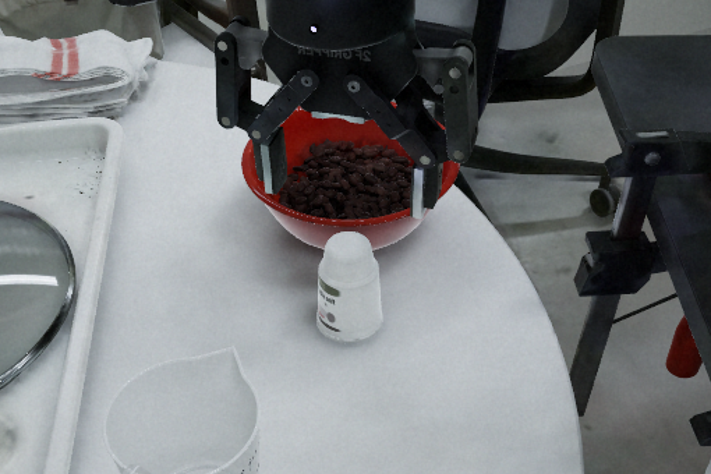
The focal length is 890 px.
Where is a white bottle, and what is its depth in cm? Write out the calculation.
Pixel: (336, 303)
Edges: (349, 231), (349, 342)
Size in pixels = 342 - 231 = 111 px
True size ≈ 7.7 cm
Depth = focal length · true size / size in pixels = 890 · 7.7 / 111 = 61.7 cm
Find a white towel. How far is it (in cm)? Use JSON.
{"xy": [110, 56], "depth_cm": 83.2}
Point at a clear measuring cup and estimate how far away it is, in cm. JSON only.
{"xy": [218, 427], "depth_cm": 52.2}
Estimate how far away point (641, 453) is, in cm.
142.8
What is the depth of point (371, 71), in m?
0.456
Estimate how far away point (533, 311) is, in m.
0.621
